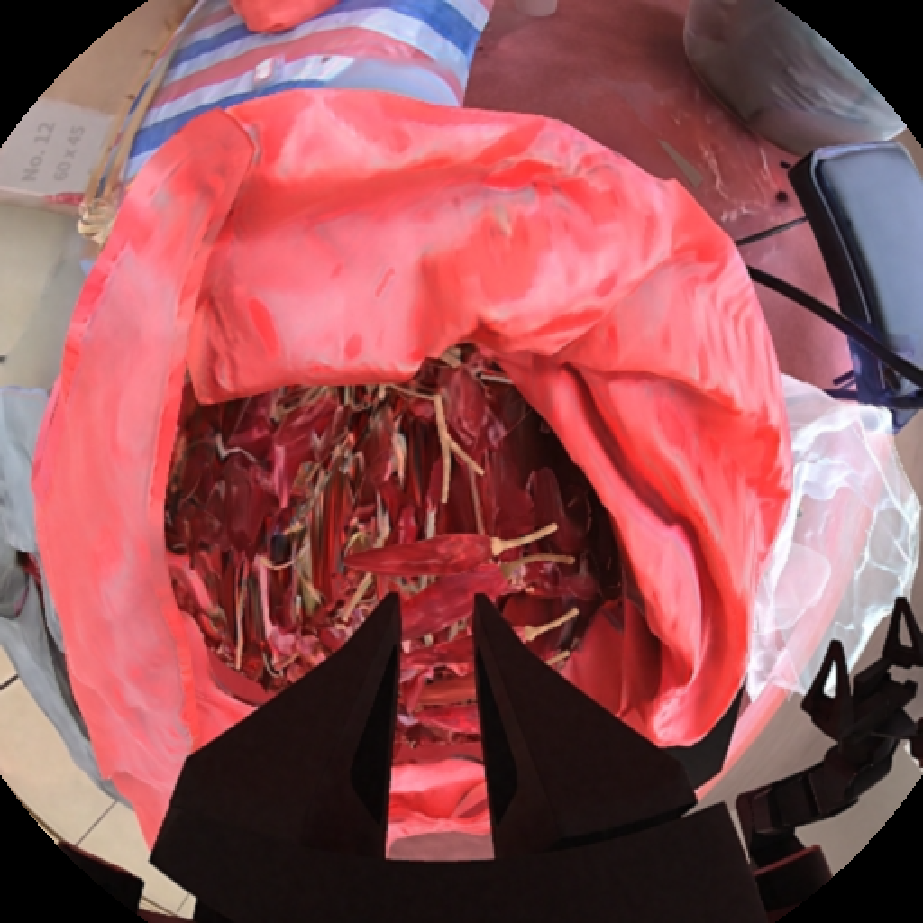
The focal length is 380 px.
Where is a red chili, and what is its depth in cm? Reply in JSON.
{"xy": [393, 561], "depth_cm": 20.0}
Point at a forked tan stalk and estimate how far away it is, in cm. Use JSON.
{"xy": [456, 449], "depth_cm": 20.3}
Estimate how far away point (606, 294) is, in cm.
12.3
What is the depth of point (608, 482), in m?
0.156
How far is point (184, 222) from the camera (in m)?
0.062
